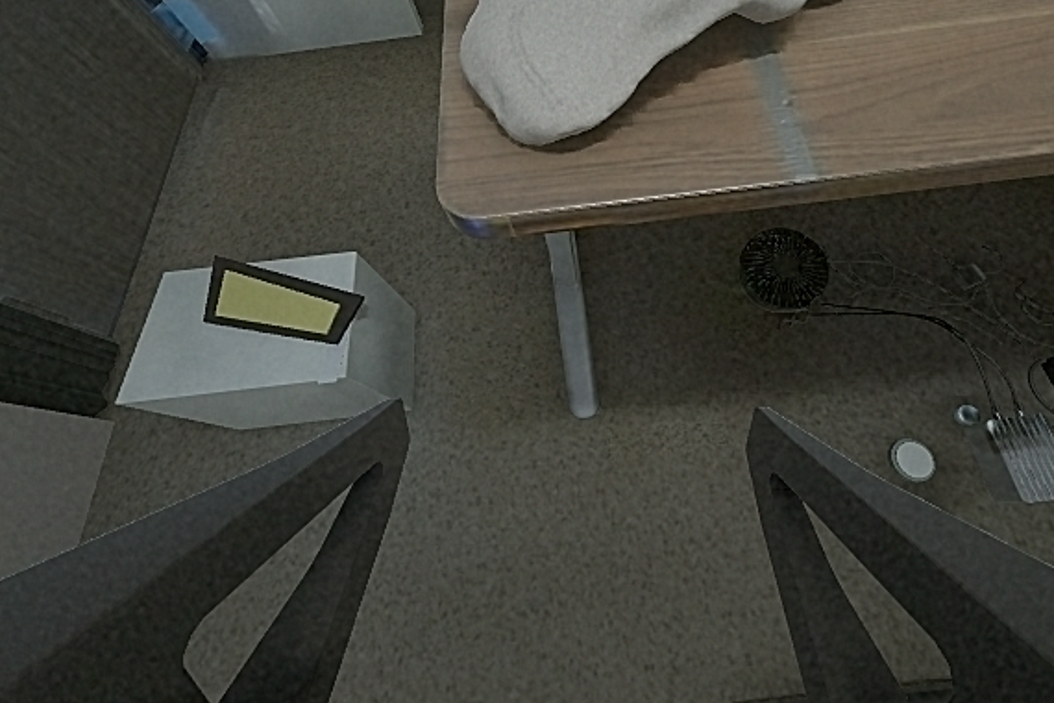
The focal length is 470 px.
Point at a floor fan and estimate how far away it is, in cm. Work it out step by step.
Location: (775, 280)
Edges: (738, 270), (830, 270)
Size in pixels = 830 - 738 = 92 px
Actual size ≈ 21.3 cm
Distance = focal length · actual size / size in pixels = 470 · 21.3 / 92 = 108.8 cm
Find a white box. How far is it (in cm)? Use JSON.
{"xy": [208, 346], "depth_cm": 87.2}
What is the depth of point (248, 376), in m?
0.843
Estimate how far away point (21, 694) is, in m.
0.039
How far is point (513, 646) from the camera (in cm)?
91.4
